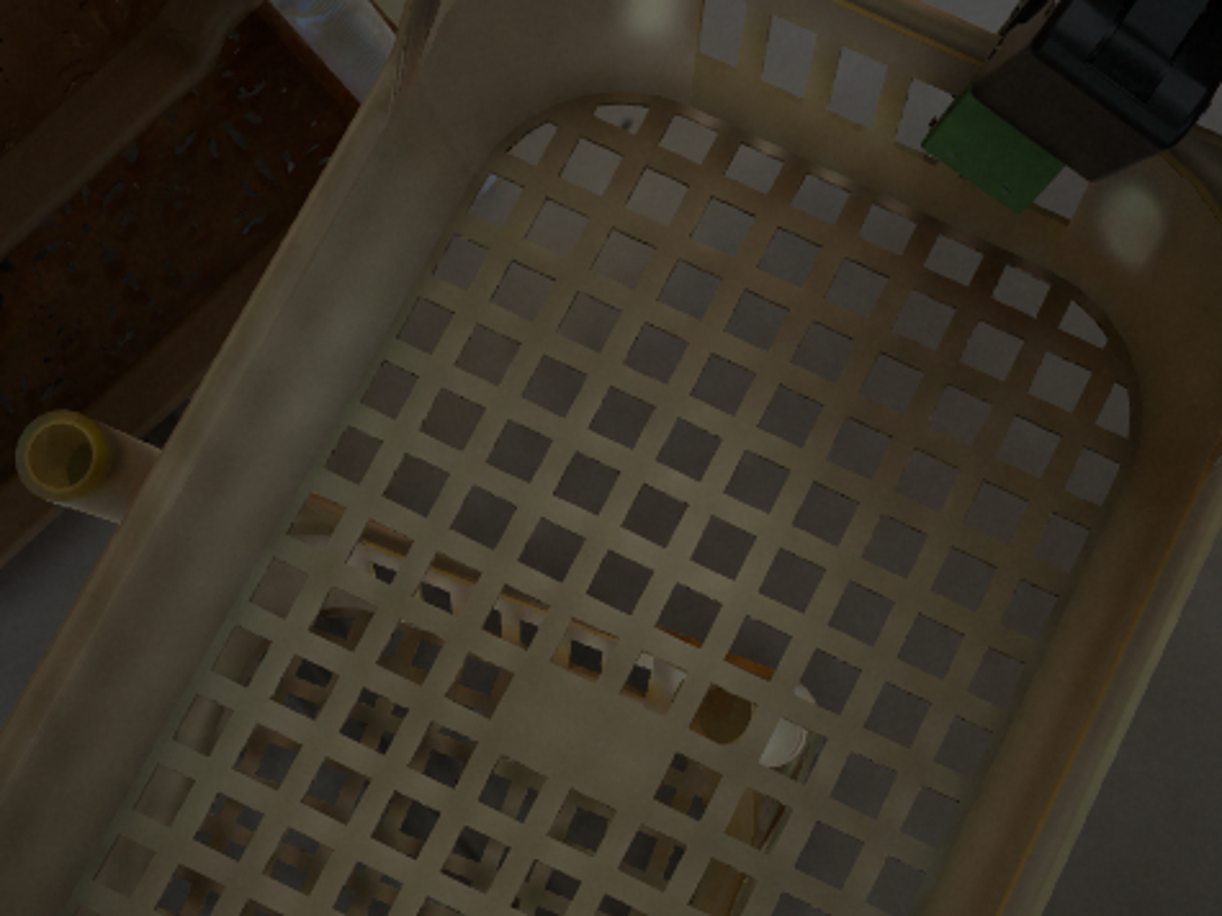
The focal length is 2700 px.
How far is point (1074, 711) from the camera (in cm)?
47.7
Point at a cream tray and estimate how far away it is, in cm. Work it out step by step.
Position in the image: (1184, 338)
Opposite edges: (198, 388), (1092, 805)
Apparent span = √((1092 - 198)² + (805 - 388)²) = 986 px
True span ≈ 17.6 cm
Distance from the camera = focal length × true span / apparent span = 2700 × 17.6 / 986 = 48.2 cm
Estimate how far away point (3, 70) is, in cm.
61.6
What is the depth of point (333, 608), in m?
0.740
